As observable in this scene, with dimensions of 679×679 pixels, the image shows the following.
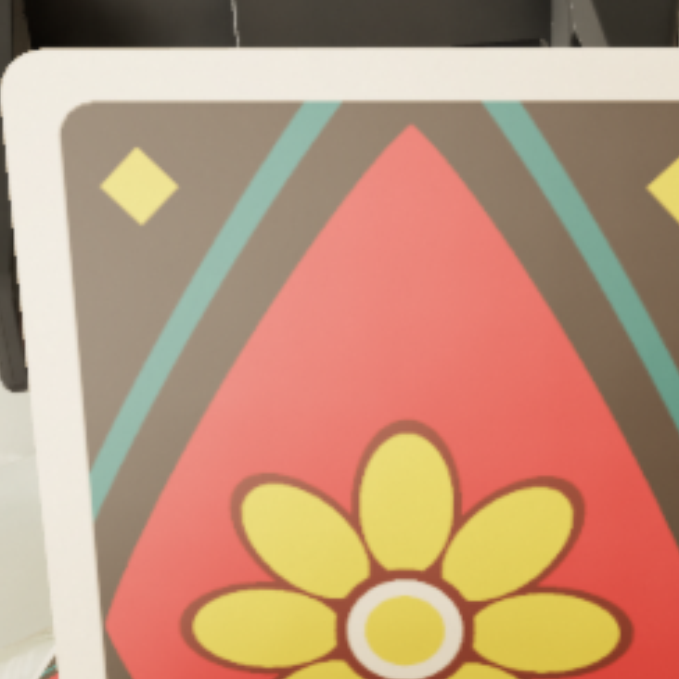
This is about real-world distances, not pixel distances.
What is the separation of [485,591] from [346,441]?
0.052 feet

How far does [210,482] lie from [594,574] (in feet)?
0.10

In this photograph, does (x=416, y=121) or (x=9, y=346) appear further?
(x=9, y=346)

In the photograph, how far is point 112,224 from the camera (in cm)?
8.9

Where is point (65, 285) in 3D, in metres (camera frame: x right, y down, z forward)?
(-0.019, -0.004, 0.091)

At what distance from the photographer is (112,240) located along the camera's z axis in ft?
0.29

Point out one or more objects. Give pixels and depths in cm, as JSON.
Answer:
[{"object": "card", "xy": [404, 285], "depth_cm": 8.9}]

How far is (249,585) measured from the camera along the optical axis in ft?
0.32

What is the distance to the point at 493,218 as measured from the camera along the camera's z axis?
0.288ft

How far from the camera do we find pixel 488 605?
3.81 inches

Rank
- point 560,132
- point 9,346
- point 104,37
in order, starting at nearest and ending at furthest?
point 560,132, point 9,346, point 104,37

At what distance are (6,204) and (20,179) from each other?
0.07m

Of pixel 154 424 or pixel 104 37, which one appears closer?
pixel 154 424

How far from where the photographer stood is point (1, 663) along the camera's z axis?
42.3cm

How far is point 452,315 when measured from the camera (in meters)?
0.09

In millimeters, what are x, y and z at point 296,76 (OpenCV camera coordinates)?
(-3, -17, 86)

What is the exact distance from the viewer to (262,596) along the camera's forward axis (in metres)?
0.10
